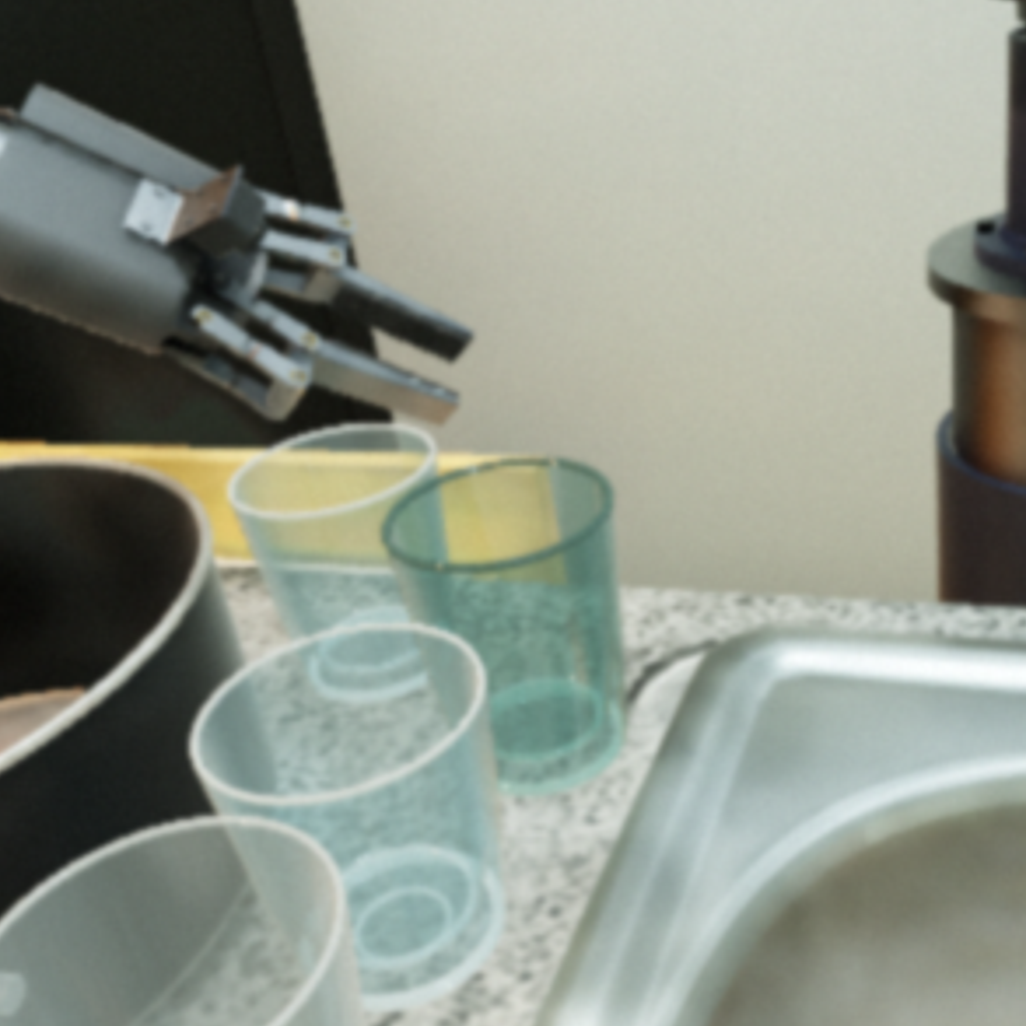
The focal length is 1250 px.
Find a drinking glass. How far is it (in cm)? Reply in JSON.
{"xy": [407, 838], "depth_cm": 30.4}
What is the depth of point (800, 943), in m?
0.36
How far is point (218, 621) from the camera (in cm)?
36.8
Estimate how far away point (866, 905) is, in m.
0.38
